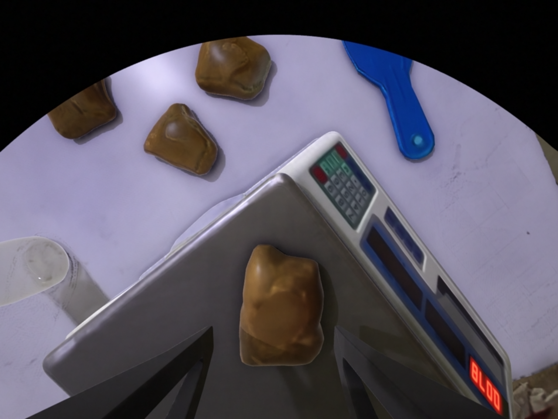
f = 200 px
Which direction along each gripper axis, and how far, to get the fingertips on the blue plastic scraper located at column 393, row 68? -> Right by 12.8 centimeters, up by 20.8 centimeters, forward by 13.9 centimeters
Looking at the wrist camera feed, what's the up/down separation between point column 330, row 260 and the gripper's pointing line? -> Up by 2.9 centimeters
Checking: how far is the brown dough portion located at column 270, row 334 from my camera right now? -> About 11.6 centimeters
How far should the hand move laterally to line up with the brown dough portion located at column 270, row 334? -> Left by 0.2 centimeters
